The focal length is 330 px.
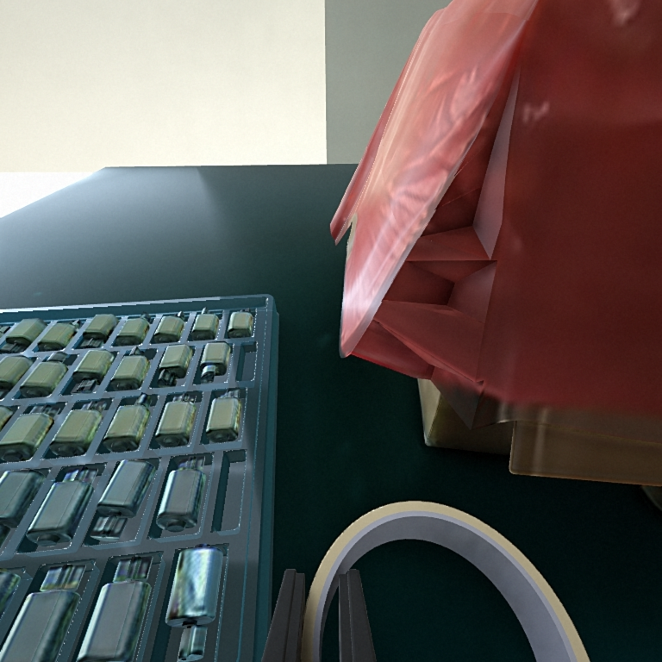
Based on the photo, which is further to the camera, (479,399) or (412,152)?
(412,152)

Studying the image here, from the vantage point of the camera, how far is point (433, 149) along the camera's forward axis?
124 millimetres

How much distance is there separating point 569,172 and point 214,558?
20.0 centimetres

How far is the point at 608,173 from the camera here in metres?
0.091

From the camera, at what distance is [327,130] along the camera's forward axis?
121.6cm

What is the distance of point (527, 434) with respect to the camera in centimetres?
11.7

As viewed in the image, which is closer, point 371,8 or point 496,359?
point 496,359

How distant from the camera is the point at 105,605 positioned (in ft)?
0.454

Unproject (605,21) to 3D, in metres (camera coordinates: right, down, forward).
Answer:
(0.066, -0.075, 0.080)

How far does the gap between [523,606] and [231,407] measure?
0.571 ft

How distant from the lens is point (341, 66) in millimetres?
1100

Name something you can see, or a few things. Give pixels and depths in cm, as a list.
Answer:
- greenish-beige motor (95, 338): 28.4 cm
- masking tape roll (421, 521): 13.6 cm
- silver-grey motor (53, 608): 13.8 cm

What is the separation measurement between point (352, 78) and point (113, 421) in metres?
1.303

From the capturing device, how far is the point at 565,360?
106mm

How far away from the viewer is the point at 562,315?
0.103m

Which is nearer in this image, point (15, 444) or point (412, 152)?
point (412, 152)

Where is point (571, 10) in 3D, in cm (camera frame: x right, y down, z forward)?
(5.8, -7.8, 8.0)

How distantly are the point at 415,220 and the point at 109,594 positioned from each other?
0.201 metres
